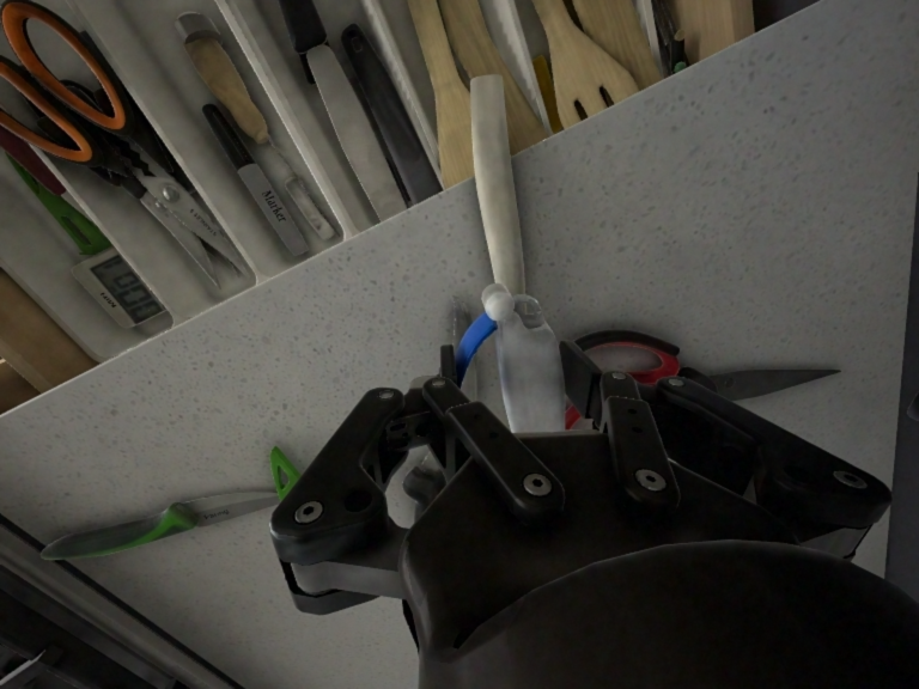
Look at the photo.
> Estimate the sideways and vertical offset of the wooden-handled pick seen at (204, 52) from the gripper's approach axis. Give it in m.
Move the gripper 0.212m to the left and 0.183m up.
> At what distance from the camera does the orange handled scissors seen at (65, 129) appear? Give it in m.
Estimated at 0.247m.
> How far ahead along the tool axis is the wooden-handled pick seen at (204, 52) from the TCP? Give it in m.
0.187m in the pointing direction.
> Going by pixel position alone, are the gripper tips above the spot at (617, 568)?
Yes.
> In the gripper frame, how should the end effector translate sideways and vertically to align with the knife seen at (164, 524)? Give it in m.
In the gripper's own frame, pointing the fingers straight at the knife seen at (164, 524) calls for a shift of 0.241m to the left and 0.146m down.
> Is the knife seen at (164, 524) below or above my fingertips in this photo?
In the photo, the knife seen at (164, 524) is below the fingertips.
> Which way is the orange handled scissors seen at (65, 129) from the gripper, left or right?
I'd say left.
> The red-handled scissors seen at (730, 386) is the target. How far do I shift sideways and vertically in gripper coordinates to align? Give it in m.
Go 0.176m to the right and 0.049m down.
